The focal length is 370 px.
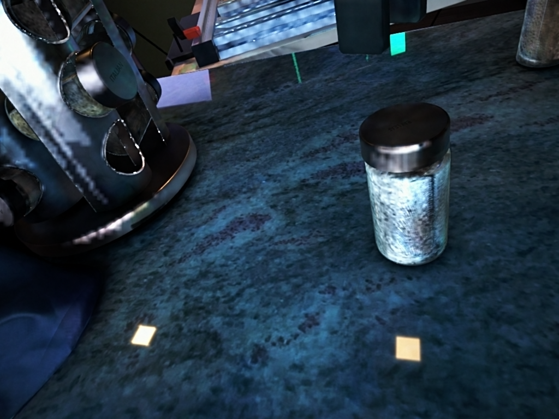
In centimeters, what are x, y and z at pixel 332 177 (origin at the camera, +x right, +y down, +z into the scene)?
(4.6, -2.8, 31.6)

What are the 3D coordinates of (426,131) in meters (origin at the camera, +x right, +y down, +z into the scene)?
(0.071, -0.037, 0.176)

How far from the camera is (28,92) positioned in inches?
9.94

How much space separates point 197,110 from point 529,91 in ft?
1.237

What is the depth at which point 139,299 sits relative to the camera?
10.67 inches

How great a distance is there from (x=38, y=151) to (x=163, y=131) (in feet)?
0.379

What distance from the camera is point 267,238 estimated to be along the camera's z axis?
283 mm

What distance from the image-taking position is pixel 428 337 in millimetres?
196

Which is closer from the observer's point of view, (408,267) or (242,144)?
(408,267)

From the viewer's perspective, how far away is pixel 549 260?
20.9cm

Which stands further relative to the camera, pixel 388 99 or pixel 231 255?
pixel 388 99

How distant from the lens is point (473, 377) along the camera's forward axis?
0.176m

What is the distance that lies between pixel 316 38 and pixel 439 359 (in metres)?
0.578

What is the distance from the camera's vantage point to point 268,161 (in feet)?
1.182

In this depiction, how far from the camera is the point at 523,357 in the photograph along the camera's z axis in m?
0.177

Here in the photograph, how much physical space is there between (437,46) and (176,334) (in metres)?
0.434

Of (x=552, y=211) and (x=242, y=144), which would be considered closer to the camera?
(x=552, y=211)

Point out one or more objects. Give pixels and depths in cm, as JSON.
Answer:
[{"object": "spice jar", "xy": [82, 105], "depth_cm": 26.8}]
